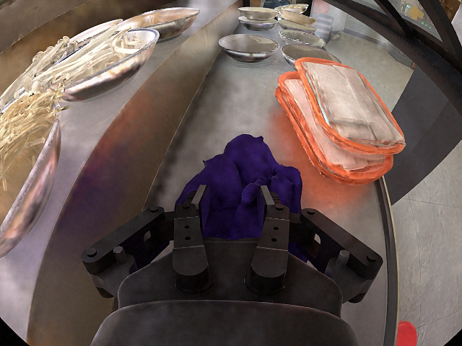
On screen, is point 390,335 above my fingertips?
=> no
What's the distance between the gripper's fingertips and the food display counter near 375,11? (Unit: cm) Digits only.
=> 29.5
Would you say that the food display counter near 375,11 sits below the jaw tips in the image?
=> no
